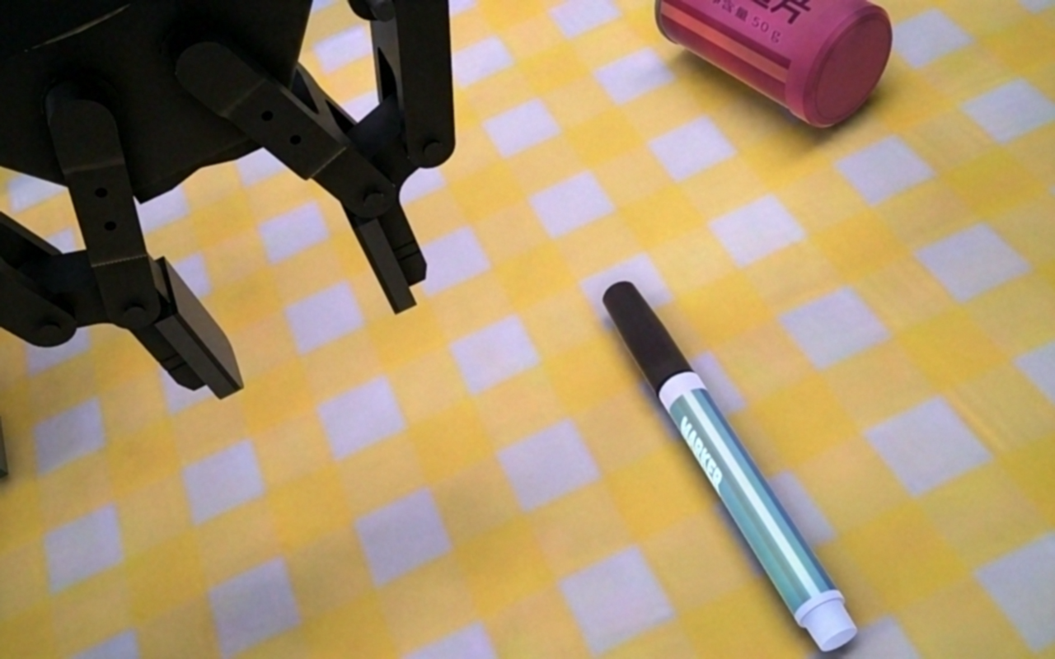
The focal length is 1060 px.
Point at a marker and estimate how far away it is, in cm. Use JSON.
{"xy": [821, 607], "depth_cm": 30.2}
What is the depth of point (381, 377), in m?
0.407
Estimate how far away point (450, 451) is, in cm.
38.0
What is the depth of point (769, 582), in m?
0.325
